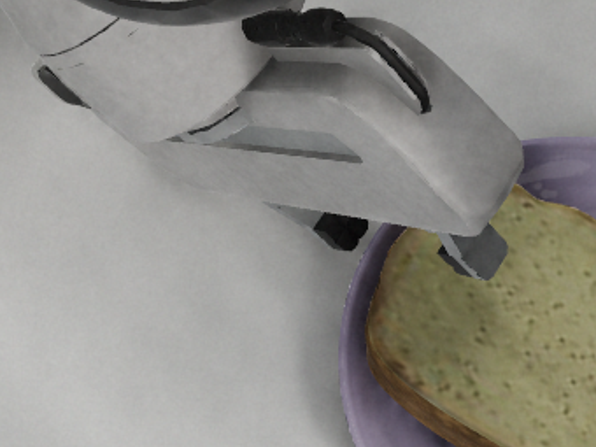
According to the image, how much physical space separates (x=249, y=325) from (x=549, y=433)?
0.139 meters

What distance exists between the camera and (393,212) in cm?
46.5

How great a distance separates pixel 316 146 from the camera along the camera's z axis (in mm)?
464

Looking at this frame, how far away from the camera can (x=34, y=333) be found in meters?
0.595

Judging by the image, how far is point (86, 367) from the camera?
588 mm

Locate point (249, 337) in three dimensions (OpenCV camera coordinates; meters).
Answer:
(-0.020, 0.049, 0.587)

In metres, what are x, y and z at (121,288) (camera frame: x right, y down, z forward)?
(-0.076, 0.028, 0.600)

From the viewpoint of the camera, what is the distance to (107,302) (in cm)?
59.8

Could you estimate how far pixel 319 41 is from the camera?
0.412 metres

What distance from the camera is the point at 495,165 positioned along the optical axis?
1.427 ft

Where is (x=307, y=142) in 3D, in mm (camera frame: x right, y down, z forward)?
(3, -28, 466)

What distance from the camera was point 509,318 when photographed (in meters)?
0.547

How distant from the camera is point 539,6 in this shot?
0.634m
